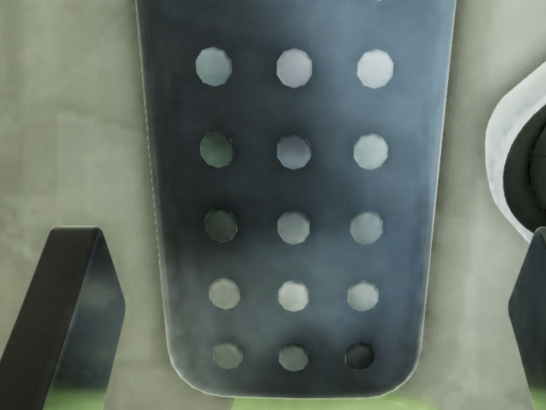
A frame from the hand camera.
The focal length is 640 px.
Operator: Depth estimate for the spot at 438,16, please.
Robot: 10.7 centimeters
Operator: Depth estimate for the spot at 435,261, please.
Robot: 14.7 centimeters
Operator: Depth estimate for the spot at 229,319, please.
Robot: 13.2 centimeters
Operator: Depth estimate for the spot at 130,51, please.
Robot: 13.1 centimeters
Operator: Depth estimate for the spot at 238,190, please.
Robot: 12.1 centimeters
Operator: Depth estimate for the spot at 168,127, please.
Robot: 11.6 centimeters
